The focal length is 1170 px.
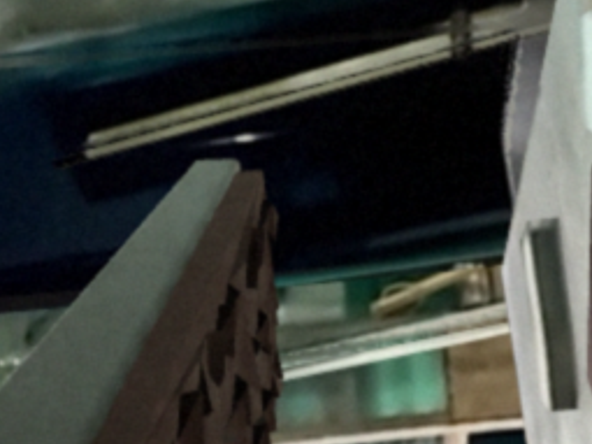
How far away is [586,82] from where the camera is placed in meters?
0.876

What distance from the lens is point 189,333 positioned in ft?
0.200

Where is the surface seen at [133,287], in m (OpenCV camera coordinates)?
(-0.009, 0.004, 0.066)

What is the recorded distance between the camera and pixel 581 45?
88.2cm

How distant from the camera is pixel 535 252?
1044 mm

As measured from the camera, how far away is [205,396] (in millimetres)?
61

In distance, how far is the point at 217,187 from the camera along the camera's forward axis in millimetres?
87

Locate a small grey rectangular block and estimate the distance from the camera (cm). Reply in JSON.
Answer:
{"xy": [553, 291], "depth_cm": 103.4}

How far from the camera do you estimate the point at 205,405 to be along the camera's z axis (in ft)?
0.200

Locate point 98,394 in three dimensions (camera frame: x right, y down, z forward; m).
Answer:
(-0.009, 0.008, 0.053)

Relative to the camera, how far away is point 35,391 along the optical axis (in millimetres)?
53
